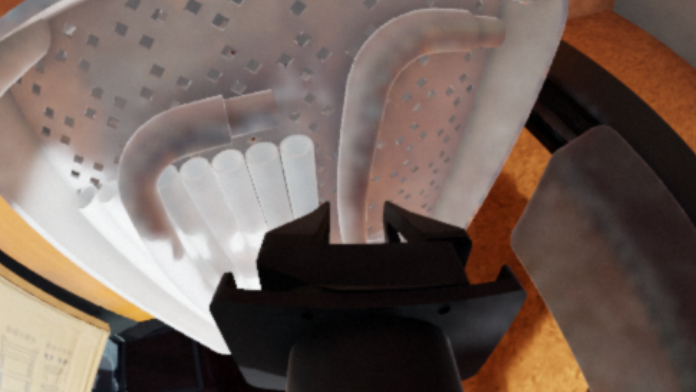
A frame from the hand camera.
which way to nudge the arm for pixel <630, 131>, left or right right
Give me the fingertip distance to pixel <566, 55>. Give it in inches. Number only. 13.9
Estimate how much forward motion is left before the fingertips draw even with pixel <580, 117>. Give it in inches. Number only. 3.2
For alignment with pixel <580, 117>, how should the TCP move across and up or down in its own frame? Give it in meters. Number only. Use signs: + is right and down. 0.248, -0.051
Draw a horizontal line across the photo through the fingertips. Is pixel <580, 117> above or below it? above
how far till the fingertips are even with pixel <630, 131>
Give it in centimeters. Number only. 3.7
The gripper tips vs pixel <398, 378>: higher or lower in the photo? higher
